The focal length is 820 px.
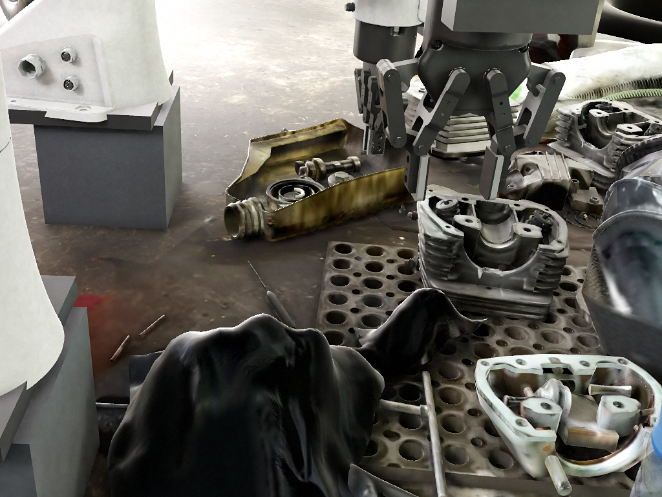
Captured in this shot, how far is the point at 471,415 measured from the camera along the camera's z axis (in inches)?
27.52

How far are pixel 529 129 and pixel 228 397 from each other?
0.29m

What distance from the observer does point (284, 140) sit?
1.12 m

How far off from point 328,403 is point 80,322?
186mm

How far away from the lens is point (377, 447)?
2.137ft

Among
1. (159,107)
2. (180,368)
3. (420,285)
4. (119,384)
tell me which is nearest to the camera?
(180,368)

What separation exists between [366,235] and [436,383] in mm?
295

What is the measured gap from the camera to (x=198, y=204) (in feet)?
3.37

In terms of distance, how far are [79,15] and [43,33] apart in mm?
44

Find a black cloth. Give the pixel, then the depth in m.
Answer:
[175, 440], 0.560 m

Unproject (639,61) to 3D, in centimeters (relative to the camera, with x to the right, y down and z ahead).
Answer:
(51.3, -31.2, 137.0)

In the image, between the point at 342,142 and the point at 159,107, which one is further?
the point at 342,142

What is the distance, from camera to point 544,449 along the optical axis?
0.60 meters

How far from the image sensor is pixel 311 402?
23.15 inches

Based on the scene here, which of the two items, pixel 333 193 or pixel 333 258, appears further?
pixel 333 193

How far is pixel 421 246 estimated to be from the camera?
0.83 m

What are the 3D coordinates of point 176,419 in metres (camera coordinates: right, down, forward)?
(-0.106, 0.117, 0.565)

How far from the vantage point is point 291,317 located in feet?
2.69
